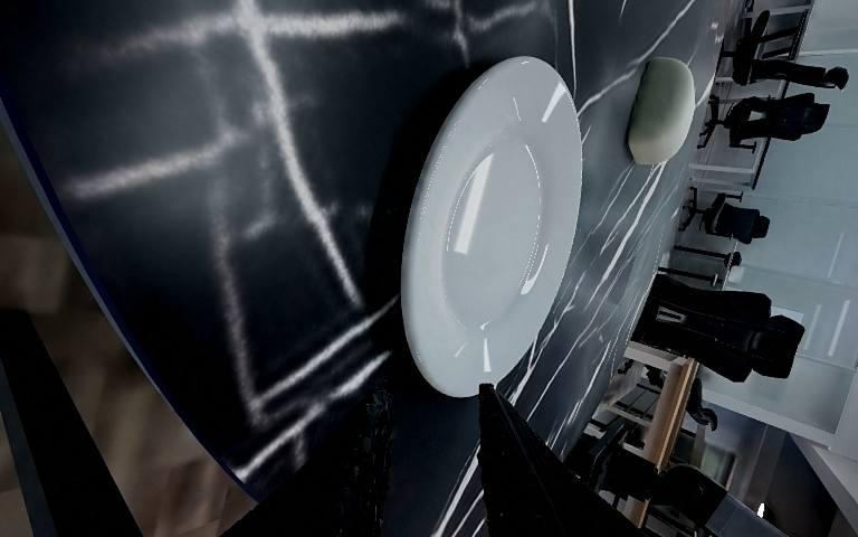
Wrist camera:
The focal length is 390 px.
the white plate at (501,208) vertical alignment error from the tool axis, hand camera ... Up 1.6 centimetres
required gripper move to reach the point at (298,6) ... Left 3.3 centimetres, up 8.8 centimetres, forward 4.1 centimetres
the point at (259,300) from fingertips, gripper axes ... Left 4.7 centimetres, up 1.9 centimetres, forward 1.9 centimetres
